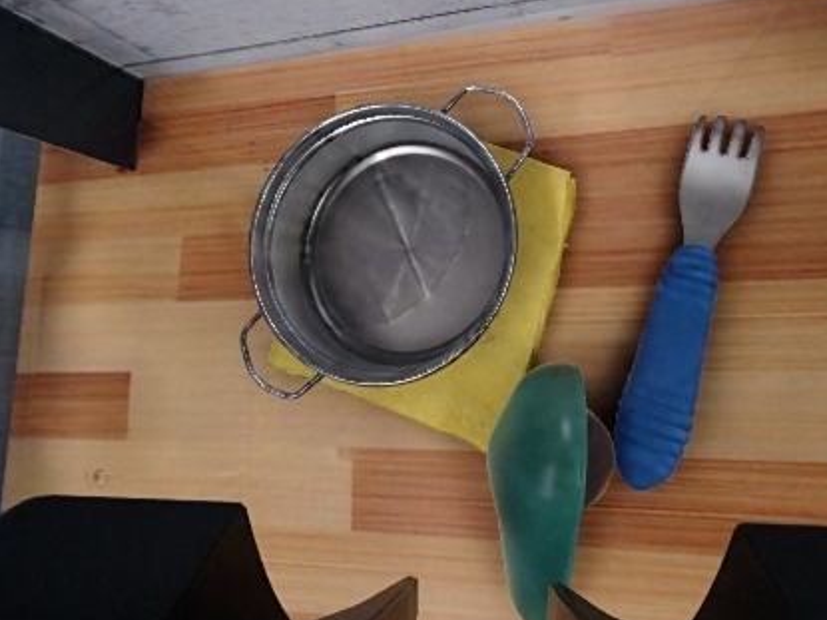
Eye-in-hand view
The camera sees the green avocado at a depth of 6 in.
The true width of the silver metal pot is 4 in.
Between the green avocado at 543,491 and the silver metal pot at 357,262, the distance is 5 in.
Along the camera's viewing axis, the silver metal pot is 9 in out.
